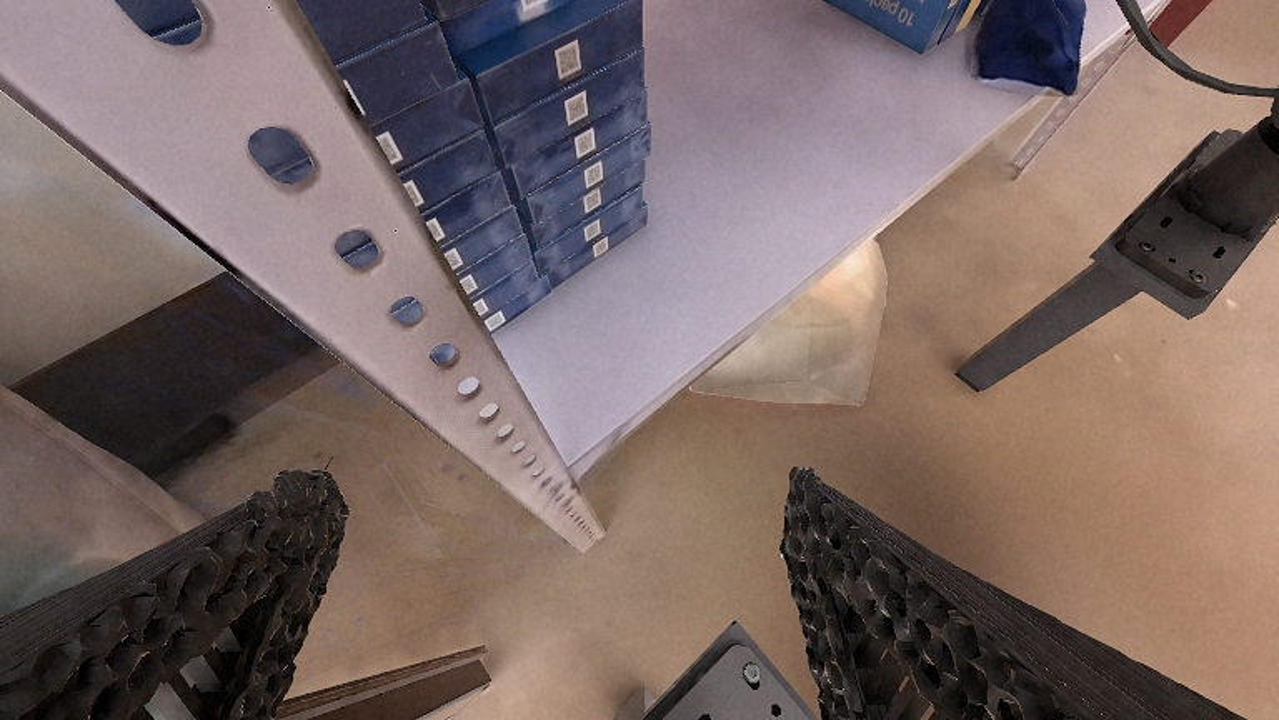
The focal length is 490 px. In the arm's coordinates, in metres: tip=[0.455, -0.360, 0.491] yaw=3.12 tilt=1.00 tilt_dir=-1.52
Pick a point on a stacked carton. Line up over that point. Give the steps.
Stacked carton: pixel (415, 135)
Spot straight below the gripper: (631, 587)
Offset right in the image ≈ -0.087 m
Offset up in the image ≈ 0.173 m
Image right, in the arm's axes = (cos(yaw), sin(yaw)) = (cos(3.12), sin(3.12)) = (-1.000, 0.022)
Image up, in the arm's axes = (-sin(yaw), cos(yaw)) = (-0.022, -1.000)
Move = offset right × image right + offset up × image up = -0.087 × (-1.000, 0.022) + 0.173 × (-0.022, -1.000) = (0.083, -0.175) m
New position = tip + move = (0.455, -0.360) + (0.083, -0.175) = (0.538, -0.535) m
Length of the move = √(0.083² + (-0.175)²) = 0.194 m
Lined up before moving (within 0.02 m)? 0.194 ≥ 0.02, so no
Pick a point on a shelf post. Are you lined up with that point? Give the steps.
Shelf post: pixel (115, 87)
Spot straight below the gripper: (631, 587)
Offset right in the image ≈ -0.056 m
Offset up in the image ≈ 0.043 m
Image right, in the arm's axes = (cos(yaw), sin(yaw)) = (cos(3.12), sin(3.12)) = (-1.000, 0.022)
Image up, in the arm's axes = (-sin(yaw), cos(yaw)) = (-0.022, -1.000)
Move = offset right × image right + offset up × image up = -0.056 × (-1.000, 0.022) + 0.043 × (-0.022, -1.000) = (0.055, -0.044) m
New position = tip + move = (0.455, -0.360) + (0.055, -0.044) = (0.510, -0.404) m
Length of the move = √(0.055² + (-0.044)²) = 0.070 m
Lined up (within 0.02 m)? 0.070 ≥ 0.02, so no
